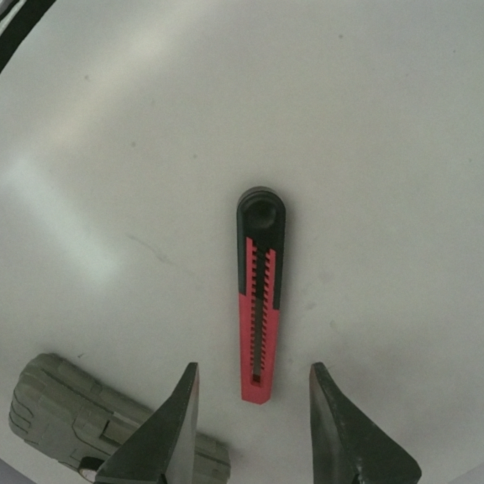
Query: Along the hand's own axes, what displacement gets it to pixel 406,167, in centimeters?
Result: right by 8 centimeters, up by 11 centimeters, forward by 3 centimeters
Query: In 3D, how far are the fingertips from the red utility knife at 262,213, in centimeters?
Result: 9 centimeters
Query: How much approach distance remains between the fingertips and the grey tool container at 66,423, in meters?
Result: 0.02 meters
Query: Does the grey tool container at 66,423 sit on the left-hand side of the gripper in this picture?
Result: yes
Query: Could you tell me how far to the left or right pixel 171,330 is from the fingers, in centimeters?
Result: left by 5 centimeters
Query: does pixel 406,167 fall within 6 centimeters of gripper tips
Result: no
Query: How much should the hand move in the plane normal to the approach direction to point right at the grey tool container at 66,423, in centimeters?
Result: left by 14 centimeters, down by 7 centimeters
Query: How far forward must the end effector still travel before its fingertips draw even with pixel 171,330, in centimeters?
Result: 5 centimeters
